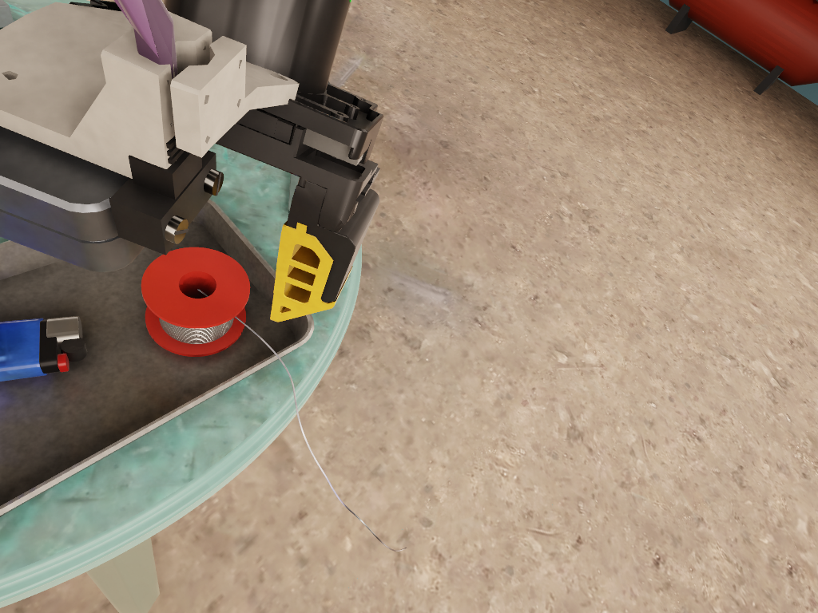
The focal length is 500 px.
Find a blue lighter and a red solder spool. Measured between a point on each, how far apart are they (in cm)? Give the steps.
Blue lighter: pixel (35, 350), depth ≈ 20.5 cm
Red solder spool: pixel (176, 281), depth ≈ 22.6 cm
Difference across the image ≈ 5.6 cm
Depth difference = 22.6 - 20.5 = 2.1 cm
Total distance = √(difference across the image² + depth difference²) = √(5.6² + 2.1²) = 6.0 cm
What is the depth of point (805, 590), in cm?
84.0
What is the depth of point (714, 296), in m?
1.287
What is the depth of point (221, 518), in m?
0.618
